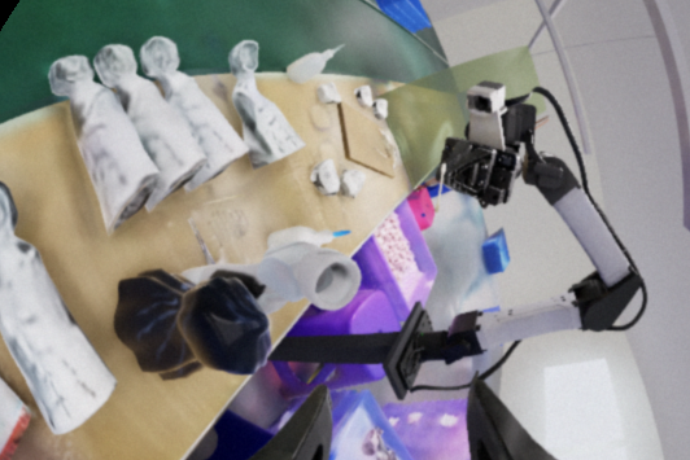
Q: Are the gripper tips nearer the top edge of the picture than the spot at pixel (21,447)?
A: Yes.
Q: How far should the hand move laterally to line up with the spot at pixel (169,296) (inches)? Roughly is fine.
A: 6 inches left.
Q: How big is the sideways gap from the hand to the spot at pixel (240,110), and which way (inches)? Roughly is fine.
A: 8 inches left.
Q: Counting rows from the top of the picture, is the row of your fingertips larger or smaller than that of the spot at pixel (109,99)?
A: Larger.
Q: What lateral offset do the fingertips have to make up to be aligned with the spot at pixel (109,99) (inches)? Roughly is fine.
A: 9 inches left.
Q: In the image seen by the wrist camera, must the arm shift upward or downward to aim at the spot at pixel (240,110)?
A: Up.
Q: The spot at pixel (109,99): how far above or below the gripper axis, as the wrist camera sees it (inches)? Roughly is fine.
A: 5 inches up.
